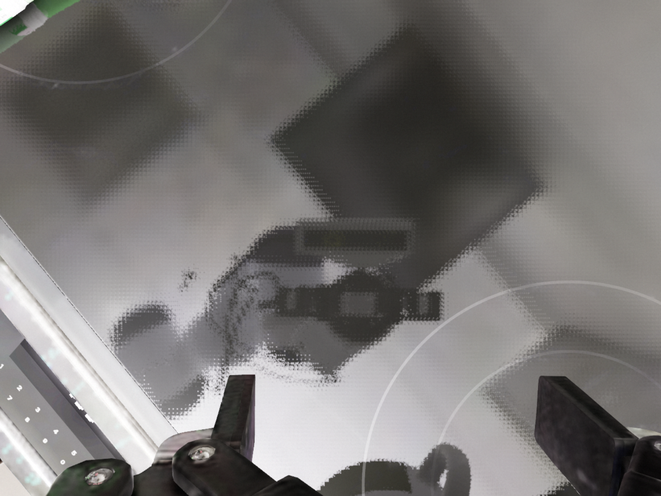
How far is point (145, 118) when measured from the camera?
29.0cm

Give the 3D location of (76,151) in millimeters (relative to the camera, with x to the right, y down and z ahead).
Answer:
(-143, -54, 290)

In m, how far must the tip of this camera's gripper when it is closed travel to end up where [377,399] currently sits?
0.130

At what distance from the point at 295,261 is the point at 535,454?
0.174 meters

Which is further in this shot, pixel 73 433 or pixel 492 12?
pixel 73 433

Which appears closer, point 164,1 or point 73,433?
point 164,1

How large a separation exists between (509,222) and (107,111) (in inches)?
9.22

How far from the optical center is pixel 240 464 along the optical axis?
0.334ft

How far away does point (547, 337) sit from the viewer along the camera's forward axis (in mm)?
291

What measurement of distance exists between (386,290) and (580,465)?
0.537 feet

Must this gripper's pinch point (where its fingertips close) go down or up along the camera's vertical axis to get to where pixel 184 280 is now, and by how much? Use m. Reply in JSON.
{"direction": "up", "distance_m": 0.027}

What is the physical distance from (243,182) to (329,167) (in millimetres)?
49

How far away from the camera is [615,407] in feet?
0.955

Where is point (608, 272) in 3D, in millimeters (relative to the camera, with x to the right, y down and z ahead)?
(156, 13, 290)

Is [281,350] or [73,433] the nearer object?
[281,350]

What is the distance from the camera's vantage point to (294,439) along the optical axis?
292mm

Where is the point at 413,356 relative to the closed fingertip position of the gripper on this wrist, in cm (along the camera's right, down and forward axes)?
(2.7, 1.6, 12.3)

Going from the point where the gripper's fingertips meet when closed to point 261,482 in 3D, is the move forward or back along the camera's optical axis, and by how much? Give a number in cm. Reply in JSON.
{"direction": "back", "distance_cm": 7.2}

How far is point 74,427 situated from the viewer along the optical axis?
320 millimetres

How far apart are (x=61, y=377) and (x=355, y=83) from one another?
237 millimetres

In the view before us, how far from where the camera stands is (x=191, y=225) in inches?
11.44

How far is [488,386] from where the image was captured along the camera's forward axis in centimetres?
29.1

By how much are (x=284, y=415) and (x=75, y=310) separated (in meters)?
0.132

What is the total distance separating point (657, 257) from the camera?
0.290m

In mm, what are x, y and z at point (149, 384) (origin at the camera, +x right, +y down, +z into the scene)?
(-102, 77, 292)
